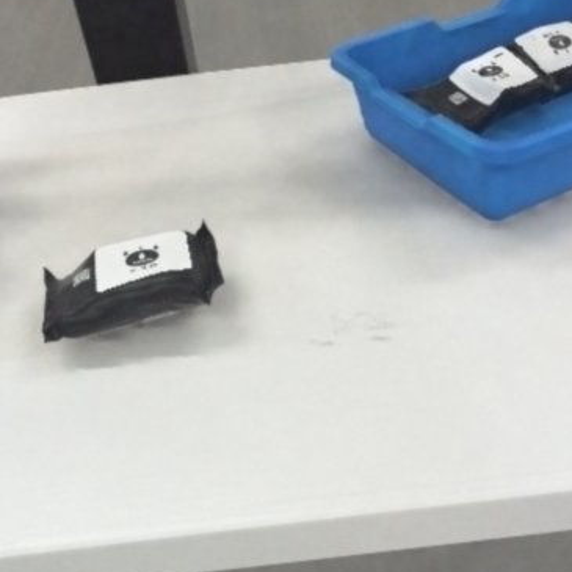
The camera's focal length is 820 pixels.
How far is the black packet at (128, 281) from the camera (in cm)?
56.3
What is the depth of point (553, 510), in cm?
45.2
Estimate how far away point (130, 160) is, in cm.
76.7
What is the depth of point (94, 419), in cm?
51.6
